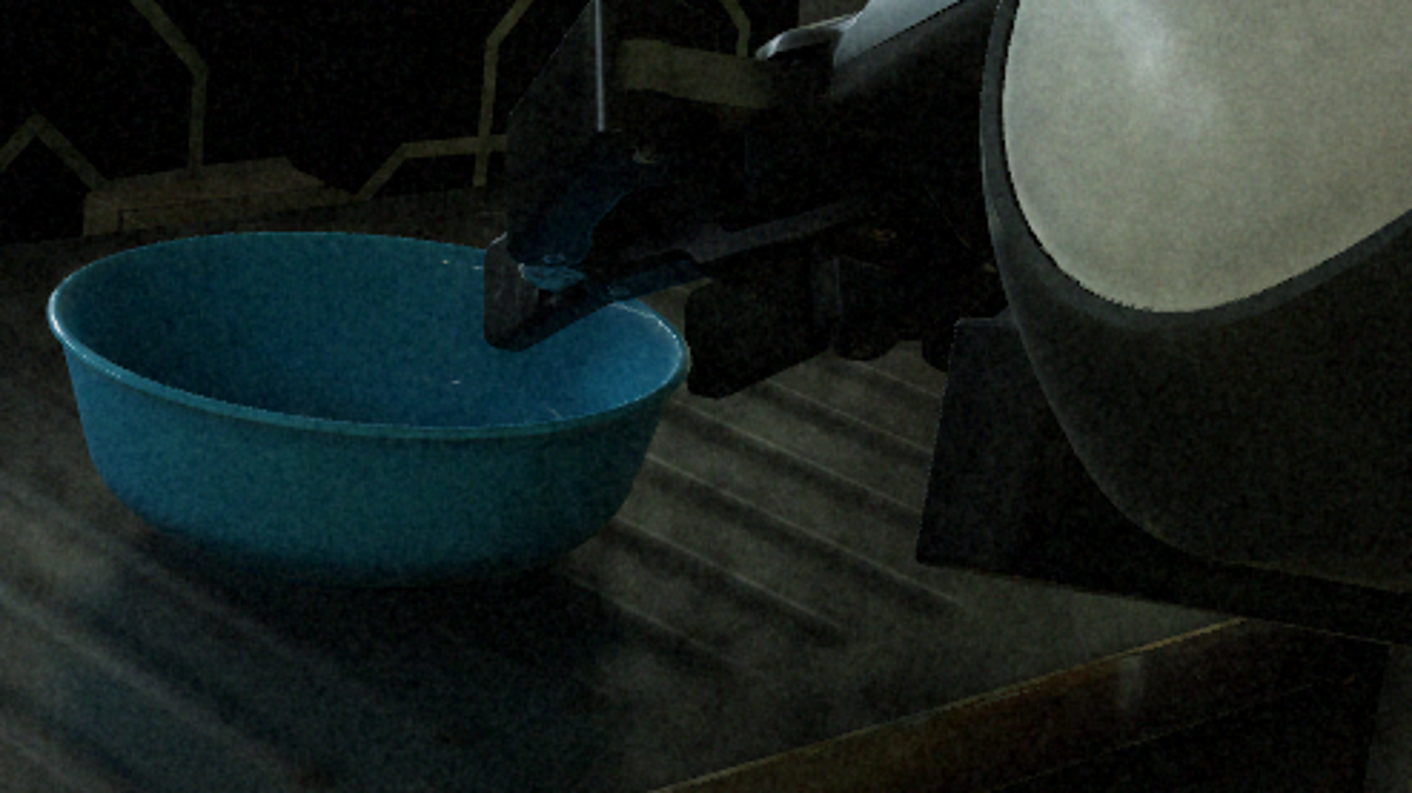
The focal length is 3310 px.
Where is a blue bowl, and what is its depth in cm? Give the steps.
Pixel: (327, 459)
Edge pixels: (80, 412), (664, 412)
Apparent size = 664 - 80 = 584 px
Actual size ~ 10.2 cm
Depth = focal length * actual size / apparent size = 3310 * 10.2 / 584 = 57.8 cm
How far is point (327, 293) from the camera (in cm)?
65.9
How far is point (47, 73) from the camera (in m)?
0.92
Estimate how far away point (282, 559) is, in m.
0.57
